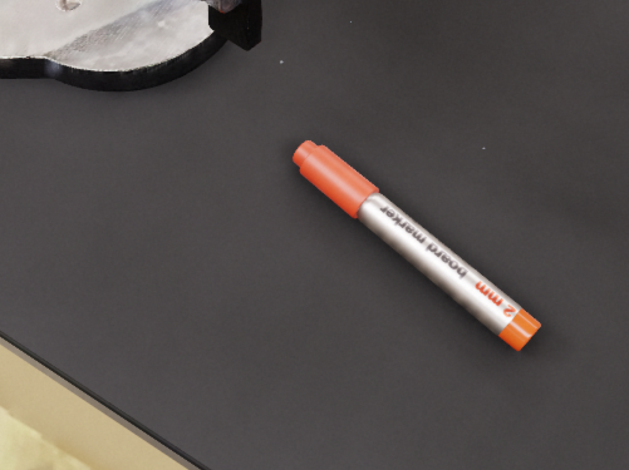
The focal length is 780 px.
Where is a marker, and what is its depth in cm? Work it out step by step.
Pixel: (413, 245)
Endpoints: (364, 200), (529, 338)
Apparent span = sqrt((529 - 364)^2 + (338 - 200)^2) = 215 px
Actual span: about 9.4 cm
Depth = focal length * actual span / apparent span = 780 * 9.4 / 215 = 34.1 cm
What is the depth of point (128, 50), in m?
0.431
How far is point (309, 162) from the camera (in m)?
0.391
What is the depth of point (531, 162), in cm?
40.7
